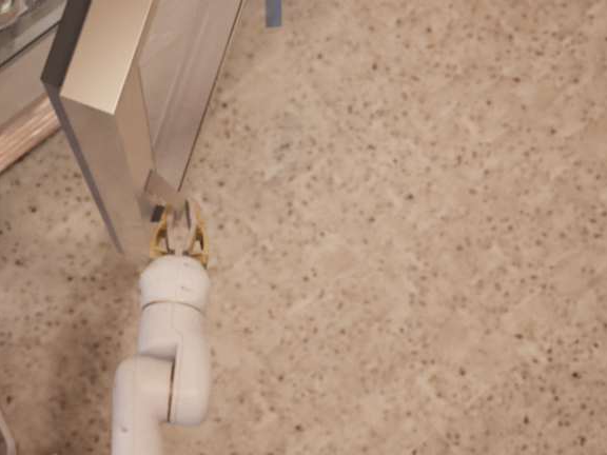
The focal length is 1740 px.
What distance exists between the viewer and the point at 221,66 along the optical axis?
2.926m

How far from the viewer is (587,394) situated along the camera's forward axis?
3.427 metres

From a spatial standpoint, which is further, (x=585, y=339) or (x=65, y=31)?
(x=585, y=339)

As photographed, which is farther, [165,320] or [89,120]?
[165,320]

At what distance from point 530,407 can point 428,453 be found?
222 millimetres

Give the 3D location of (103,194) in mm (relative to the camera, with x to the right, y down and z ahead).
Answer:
(-245, -41, 2143)

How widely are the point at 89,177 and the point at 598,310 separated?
1613 mm

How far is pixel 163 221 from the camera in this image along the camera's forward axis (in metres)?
2.264

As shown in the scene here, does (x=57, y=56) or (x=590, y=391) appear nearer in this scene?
(x=57, y=56)

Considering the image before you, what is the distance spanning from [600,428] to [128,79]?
81.37 inches

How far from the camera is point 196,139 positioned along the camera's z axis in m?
2.905

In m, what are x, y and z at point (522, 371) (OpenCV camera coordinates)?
(0.430, 0.283, 3.425)

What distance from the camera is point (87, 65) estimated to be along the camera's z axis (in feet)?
5.084

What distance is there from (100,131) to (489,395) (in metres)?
1.886

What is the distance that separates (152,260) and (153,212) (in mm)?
182

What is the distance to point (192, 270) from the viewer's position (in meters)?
2.213

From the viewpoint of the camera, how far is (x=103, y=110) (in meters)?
1.545

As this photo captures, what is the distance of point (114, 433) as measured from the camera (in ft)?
7.066

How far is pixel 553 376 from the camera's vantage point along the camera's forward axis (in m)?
3.427

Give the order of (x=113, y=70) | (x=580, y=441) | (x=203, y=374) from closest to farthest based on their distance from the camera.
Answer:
(x=113, y=70) → (x=203, y=374) → (x=580, y=441)

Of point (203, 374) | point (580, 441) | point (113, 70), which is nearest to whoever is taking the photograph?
point (113, 70)

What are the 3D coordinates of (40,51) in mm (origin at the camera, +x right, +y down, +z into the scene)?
(-454, -305, 3014)

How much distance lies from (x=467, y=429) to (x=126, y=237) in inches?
43.10
